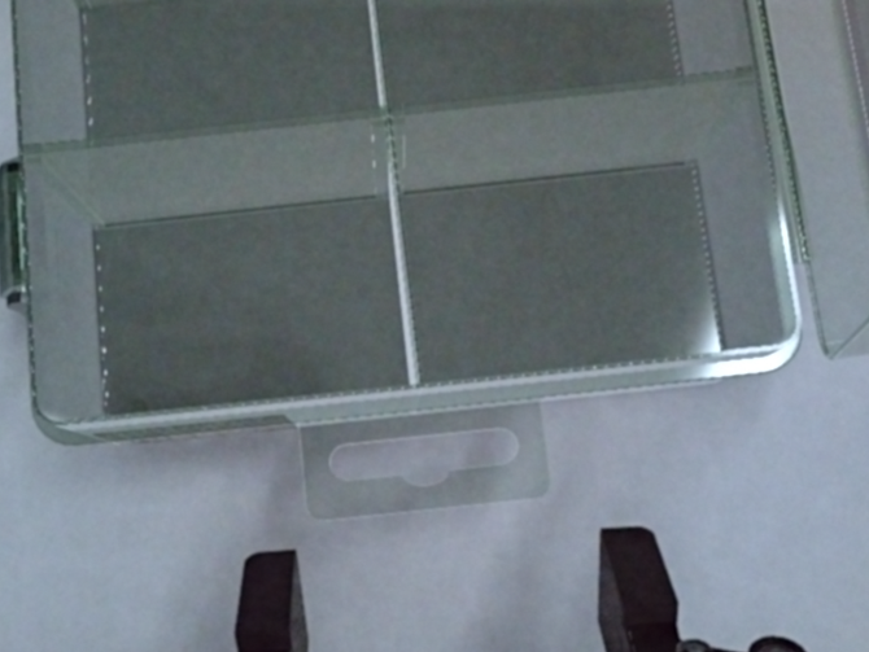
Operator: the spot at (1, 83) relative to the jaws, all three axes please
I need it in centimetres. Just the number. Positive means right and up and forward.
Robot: (-9.0, 4.8, 11.3)
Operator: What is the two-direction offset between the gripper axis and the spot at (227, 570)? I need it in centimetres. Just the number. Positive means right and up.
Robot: (-4.0, -3.1)
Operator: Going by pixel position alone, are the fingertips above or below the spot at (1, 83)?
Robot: below
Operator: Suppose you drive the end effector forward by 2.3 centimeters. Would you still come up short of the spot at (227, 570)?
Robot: yes
